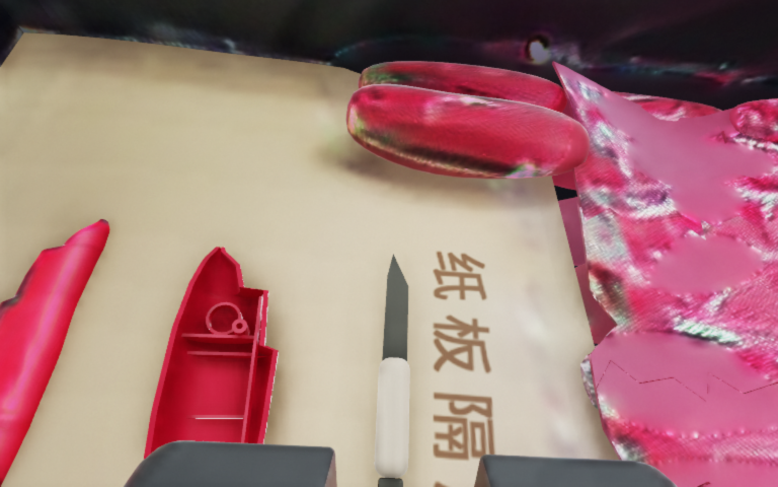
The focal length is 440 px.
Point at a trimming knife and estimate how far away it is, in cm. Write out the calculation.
Position in the image: (395, 410)
Edges: (379, 370), (410, 371)
Size in pixels = √((410 - 379)² + (371 - 370)²) = 31 px
True size ≈ 1.1 cm
Depth = focal length · true size / size in pixels = 440 · 1.1 / 31 = 15.6 cm
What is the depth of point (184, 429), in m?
0.171
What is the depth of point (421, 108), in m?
0.217
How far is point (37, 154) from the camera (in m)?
0.239
